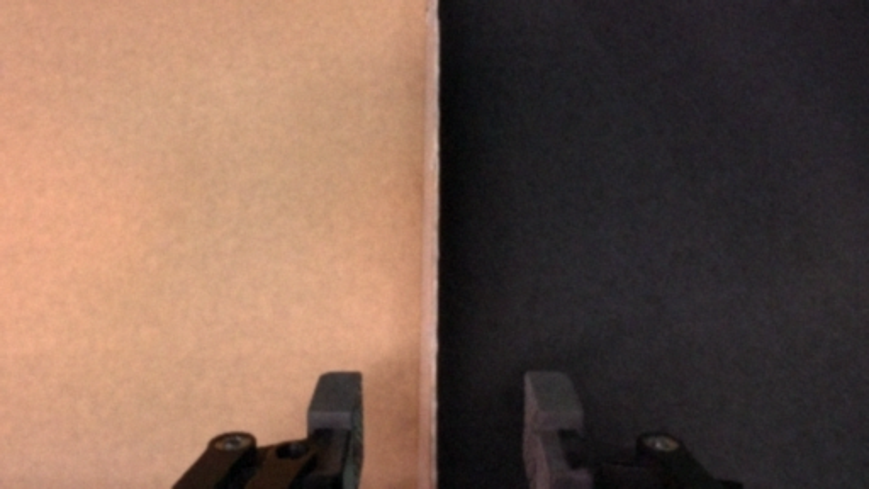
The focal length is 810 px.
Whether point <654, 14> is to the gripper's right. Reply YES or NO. YES.
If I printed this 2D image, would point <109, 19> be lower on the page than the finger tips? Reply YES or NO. NO.
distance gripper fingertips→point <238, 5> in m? ~0.151 m.
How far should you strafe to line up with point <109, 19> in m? Left: 0.098 m.
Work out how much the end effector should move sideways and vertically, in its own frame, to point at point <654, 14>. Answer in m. Right: 0.064 m, then up: 0.078 m.
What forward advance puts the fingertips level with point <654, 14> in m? ~0.113 m.
